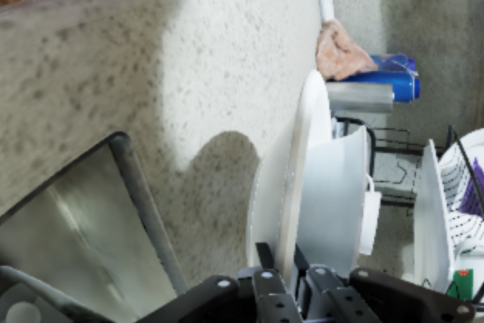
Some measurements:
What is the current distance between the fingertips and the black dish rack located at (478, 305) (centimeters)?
36.5 centimeters

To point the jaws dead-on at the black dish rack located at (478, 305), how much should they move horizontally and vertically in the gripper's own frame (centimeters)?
32.5 centimeters to the right, then 14.5 centimeters down

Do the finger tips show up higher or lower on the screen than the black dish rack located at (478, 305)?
higher

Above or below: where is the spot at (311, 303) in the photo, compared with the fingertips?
below

